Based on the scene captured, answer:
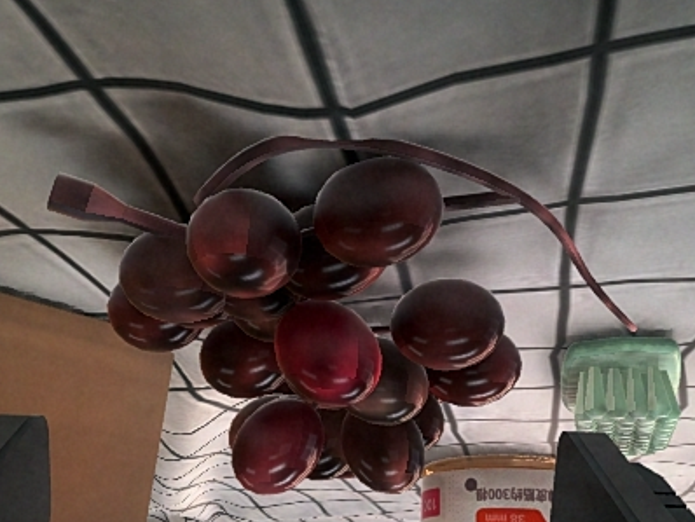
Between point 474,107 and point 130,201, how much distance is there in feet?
0.230

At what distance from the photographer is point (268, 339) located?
163mm

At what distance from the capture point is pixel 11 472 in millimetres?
126

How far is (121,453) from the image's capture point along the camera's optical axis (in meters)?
0.226

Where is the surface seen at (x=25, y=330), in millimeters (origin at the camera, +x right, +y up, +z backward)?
(-78, -17, -211)

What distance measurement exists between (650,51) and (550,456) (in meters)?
0.316

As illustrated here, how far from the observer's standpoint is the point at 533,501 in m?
0.381

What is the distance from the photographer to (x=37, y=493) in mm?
139

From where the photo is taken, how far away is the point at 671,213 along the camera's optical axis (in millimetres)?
162

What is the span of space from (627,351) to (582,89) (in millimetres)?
119

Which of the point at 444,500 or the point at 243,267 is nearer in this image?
the point at 243,267

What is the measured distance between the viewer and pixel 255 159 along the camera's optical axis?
0.422 ft

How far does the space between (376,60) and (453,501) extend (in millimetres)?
317

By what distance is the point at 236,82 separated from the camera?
0.118 m

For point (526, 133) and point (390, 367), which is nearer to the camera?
point (526, 133)

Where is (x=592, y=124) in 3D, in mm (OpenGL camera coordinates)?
(37, 21, -131)

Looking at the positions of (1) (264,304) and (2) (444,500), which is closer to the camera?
(1) (264,304)
